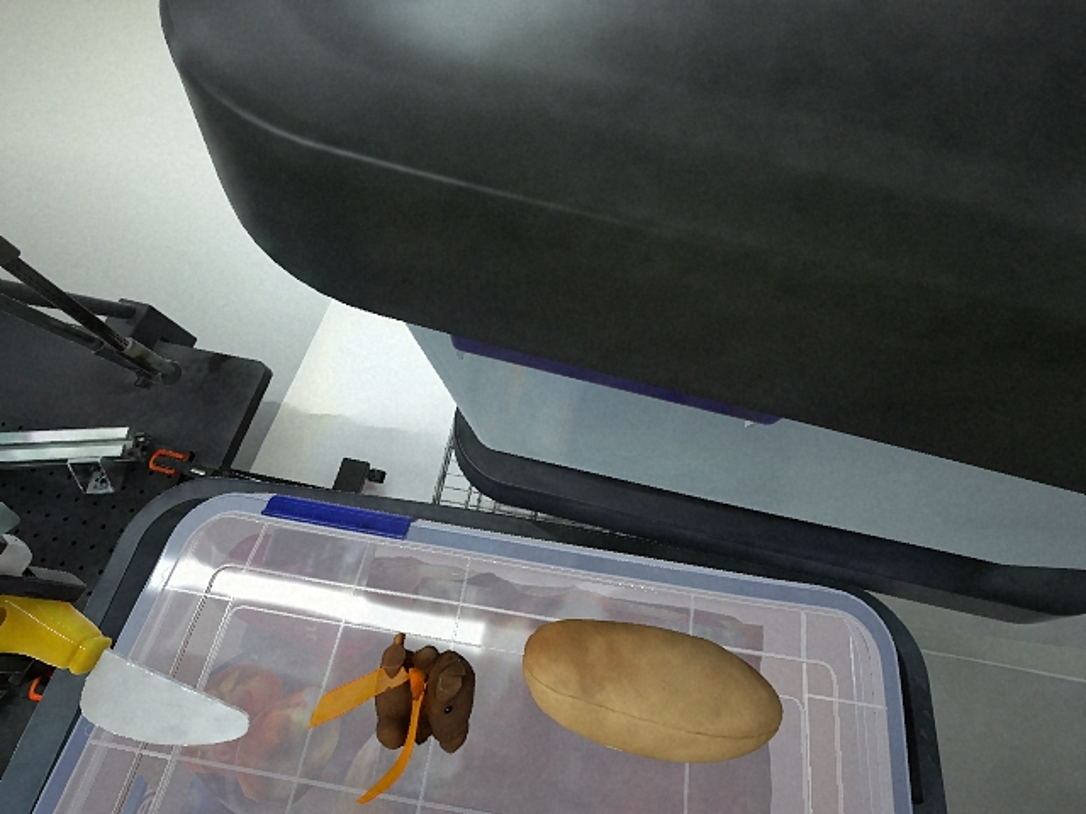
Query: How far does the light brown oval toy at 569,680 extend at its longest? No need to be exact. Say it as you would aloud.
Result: Thirteen centimetres
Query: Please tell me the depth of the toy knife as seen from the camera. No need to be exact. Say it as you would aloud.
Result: Nineteen centimetres
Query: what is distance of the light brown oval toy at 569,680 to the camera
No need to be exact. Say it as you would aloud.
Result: Twenty-two centimetres
